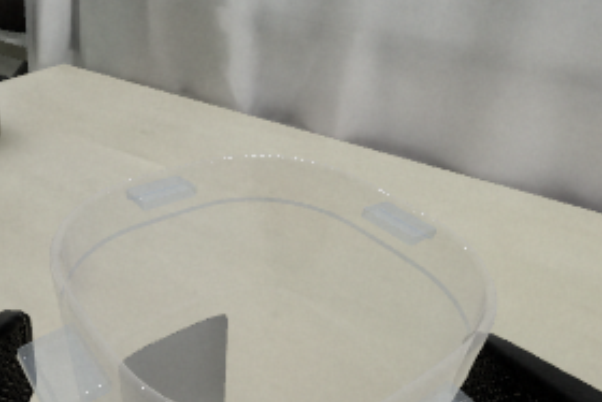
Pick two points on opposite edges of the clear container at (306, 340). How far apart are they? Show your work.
Real span ≈ 6.9 cm
Edge pixels: (17, 353), (475, 357)
Apparent span = √((475 − 17)² + (357 − 353)²) = 458 px
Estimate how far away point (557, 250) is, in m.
0.409
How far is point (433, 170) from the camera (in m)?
0.515
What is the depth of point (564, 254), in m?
0.404
